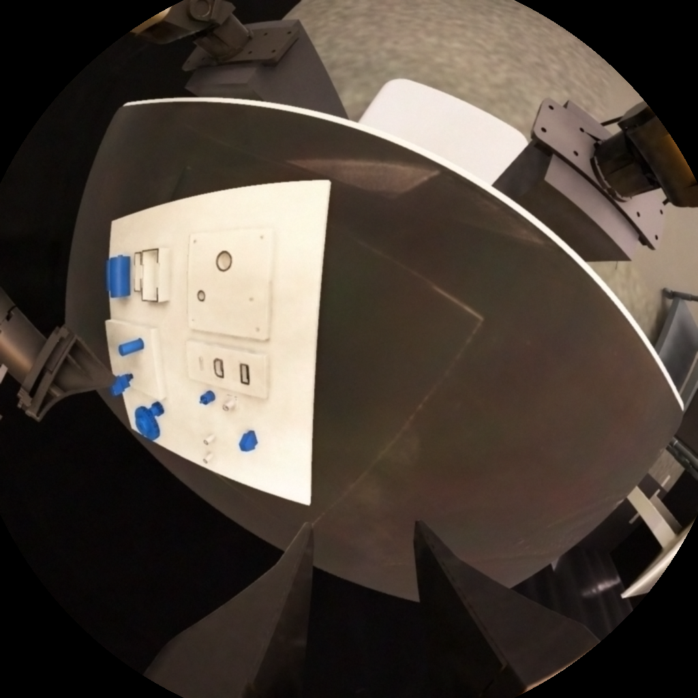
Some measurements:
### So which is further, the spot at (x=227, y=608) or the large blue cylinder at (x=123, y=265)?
the large blue cylinder at (x=123, y=265)

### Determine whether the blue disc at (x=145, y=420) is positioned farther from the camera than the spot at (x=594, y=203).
yes

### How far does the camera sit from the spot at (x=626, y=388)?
0.191 m

